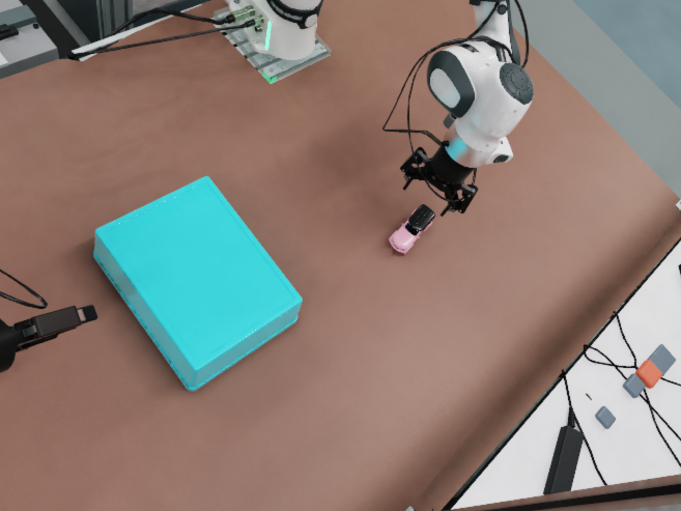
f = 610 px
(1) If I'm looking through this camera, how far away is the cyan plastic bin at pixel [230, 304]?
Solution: Approx. 1081 mm
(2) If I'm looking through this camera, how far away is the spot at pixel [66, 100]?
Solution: Approx. 1286 mm
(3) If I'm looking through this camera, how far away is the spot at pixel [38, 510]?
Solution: Approx. 972 mm
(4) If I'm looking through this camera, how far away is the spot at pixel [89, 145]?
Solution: Approx. 1254 mm
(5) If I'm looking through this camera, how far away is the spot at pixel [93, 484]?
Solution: Approx. 1005 mm
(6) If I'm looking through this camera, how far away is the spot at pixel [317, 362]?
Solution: Approx. 1187 mm
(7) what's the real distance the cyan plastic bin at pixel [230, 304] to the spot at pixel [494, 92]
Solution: Approx. 567 mm
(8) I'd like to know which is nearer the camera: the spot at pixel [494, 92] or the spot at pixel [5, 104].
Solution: The spot at pixel [494, 92]
